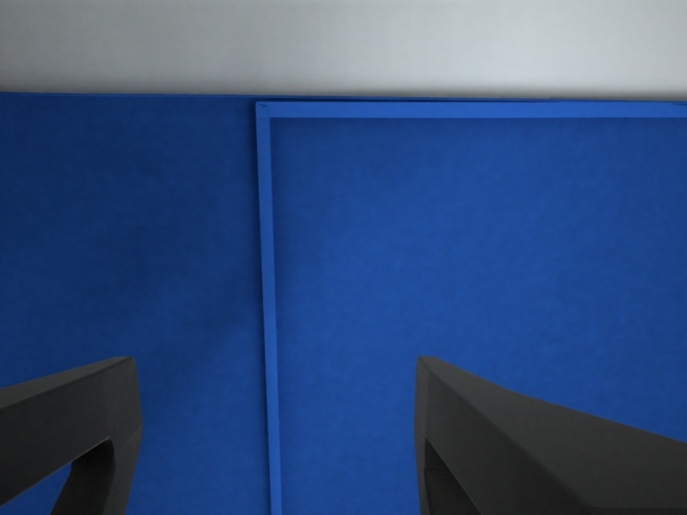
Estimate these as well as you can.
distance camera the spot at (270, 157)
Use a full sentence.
The spot at (270, 157) has a depth from the camera of 6.4 inches.
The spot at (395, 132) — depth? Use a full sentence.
The camera sees the spot at (395, 132) at a depth of 6.4 inches.
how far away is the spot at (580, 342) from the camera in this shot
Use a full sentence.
The spot at (580, 342) is at a depth of 7.5 inches.
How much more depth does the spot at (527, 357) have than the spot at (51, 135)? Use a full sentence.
The spot at (527, 357) is more remote from the camera than the spot at (51, 135) by 1.1 inches.
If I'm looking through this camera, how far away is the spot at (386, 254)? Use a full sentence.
In this image, the depth of the spot at (386, 254) is roughly 7.0 inches.
